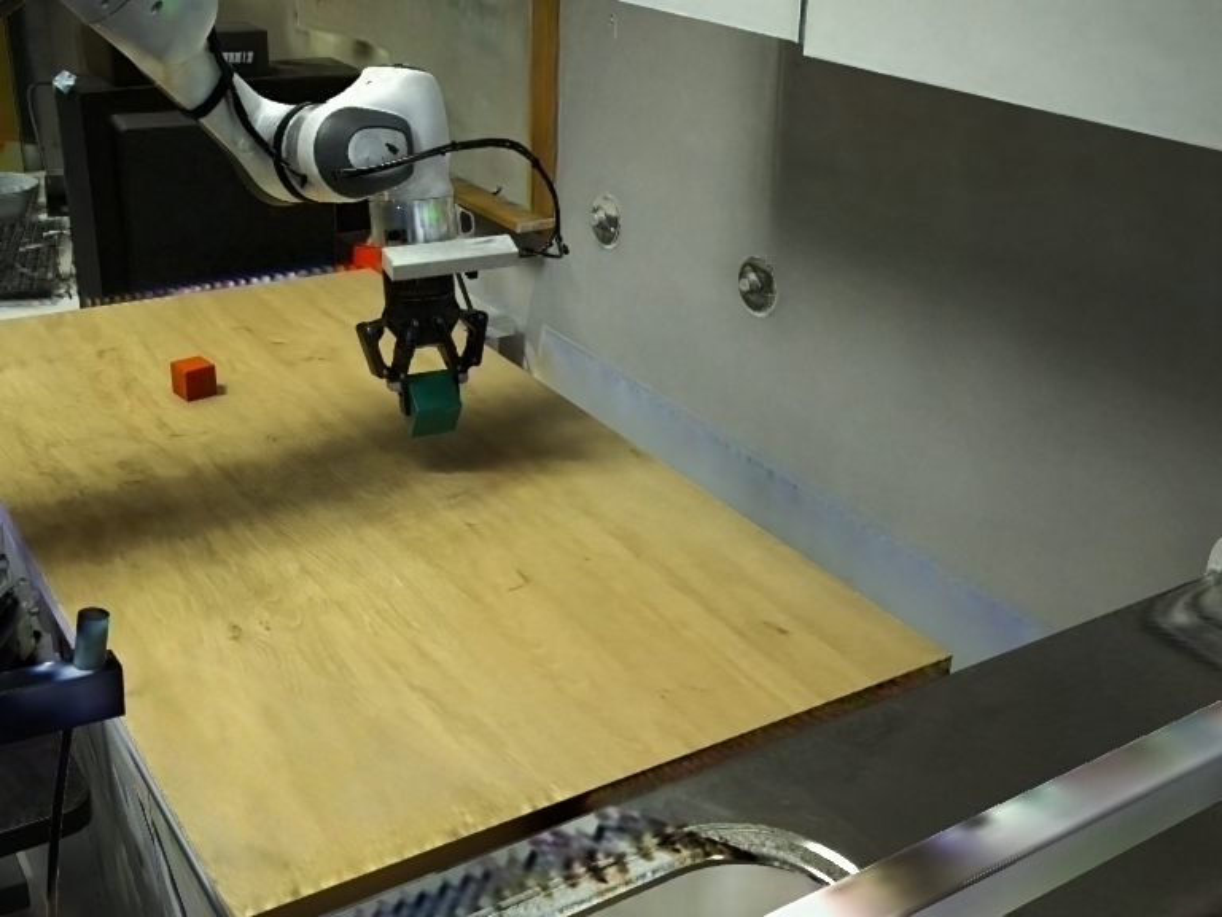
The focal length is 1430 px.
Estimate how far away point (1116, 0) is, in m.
1.06
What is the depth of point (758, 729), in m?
1.15
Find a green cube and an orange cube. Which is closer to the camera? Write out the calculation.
Green cube: at (433, 411), depth ≈ 150.4 cm
Orange cube: at (190, 376), depth ≈ 167.7 cm
Comparison: 150.4 < 167.7
Closer to the camera: green cube
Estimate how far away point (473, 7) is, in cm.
239.1
